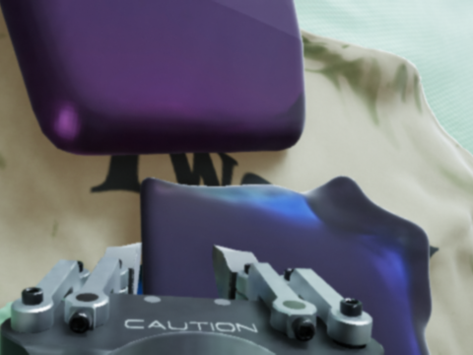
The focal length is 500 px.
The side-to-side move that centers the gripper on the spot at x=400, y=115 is 223 mm to the right.
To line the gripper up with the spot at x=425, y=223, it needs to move 219 mm to the right.
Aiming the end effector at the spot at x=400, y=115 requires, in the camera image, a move up.
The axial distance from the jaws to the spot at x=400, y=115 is 256 mm.
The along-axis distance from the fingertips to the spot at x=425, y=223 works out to 191 mm.
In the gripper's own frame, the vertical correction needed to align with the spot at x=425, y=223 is 30 mm down.
